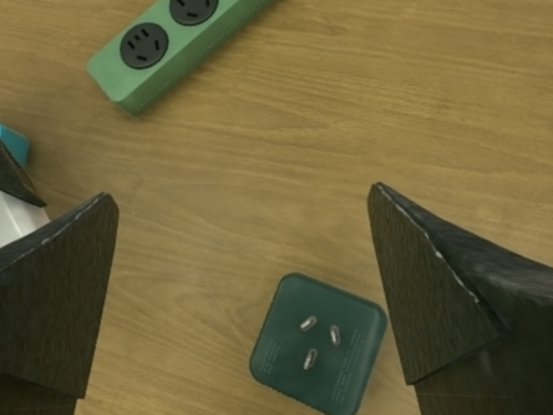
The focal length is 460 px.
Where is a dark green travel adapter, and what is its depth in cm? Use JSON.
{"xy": [294, 358], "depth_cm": 22.0}
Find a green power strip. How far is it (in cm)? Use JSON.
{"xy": [163, 49], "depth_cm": 31.0}
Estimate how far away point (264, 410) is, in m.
0.270
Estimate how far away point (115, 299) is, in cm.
30.4
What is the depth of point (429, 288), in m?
0.102
